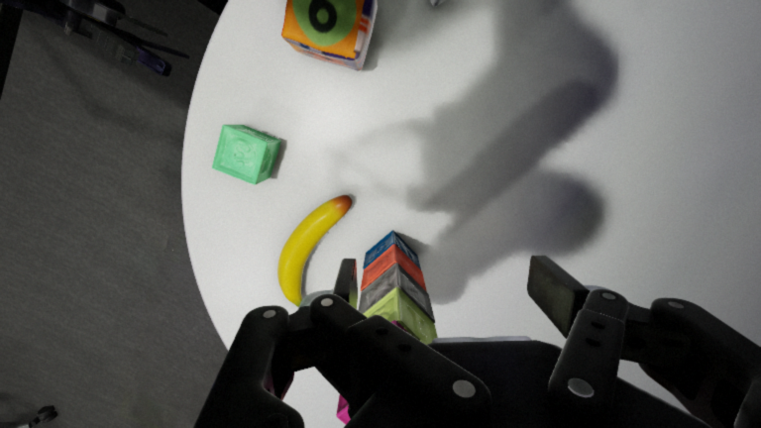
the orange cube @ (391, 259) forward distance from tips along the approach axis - 0.177 m
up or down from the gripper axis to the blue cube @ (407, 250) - Down
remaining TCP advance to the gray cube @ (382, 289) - 0.127 m
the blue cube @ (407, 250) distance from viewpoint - 0.441 m
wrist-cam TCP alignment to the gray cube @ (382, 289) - Left 0.028 m, then down 0.091 m
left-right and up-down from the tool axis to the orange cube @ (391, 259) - Left 0.017 m, then down 0.080 m
